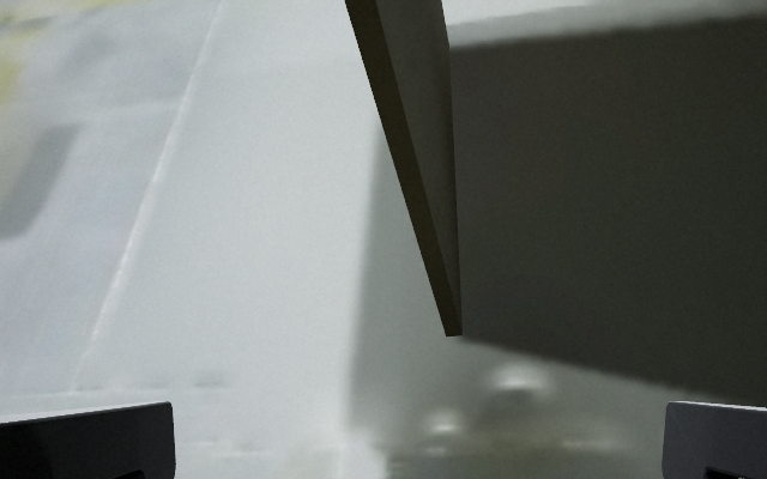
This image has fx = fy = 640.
Q: What vertical jog, in the gripper frame, puts the fingertips in line with the spot at pixel x=400, y=138?
A: Target offset 48 millimetres up.
Q: What is the depth gap between the gripper fingertips and the spot at pixel x=394, y=56, along the approach direction only?
A: 332 millimetres along the approach axis.
Q: Is the spot at pixel x=400, y=138 still farther away than 170 millimetres along the line the tool tip is pointing? (Y/N)
A: Y
Q: How far away from the fingertips is the spot at pixel x=414, y=204?
A: 410 millimetres.
Q: From the camera's perspective on the wrist, up or down to point at the spot at pixel x=394, y=56?
A: In the picture, up.
